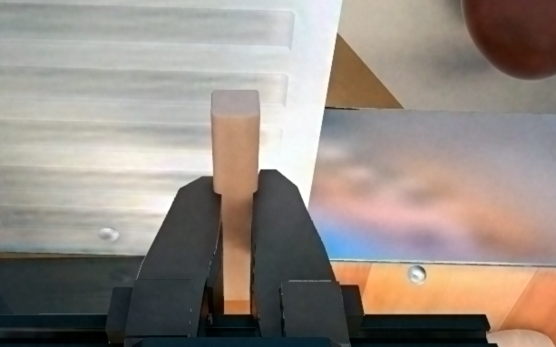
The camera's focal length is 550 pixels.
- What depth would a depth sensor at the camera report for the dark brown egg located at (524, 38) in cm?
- 20.2 cm.
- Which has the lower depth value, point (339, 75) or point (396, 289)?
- Point (396, 289).
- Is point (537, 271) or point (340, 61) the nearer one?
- Point (537, 271).
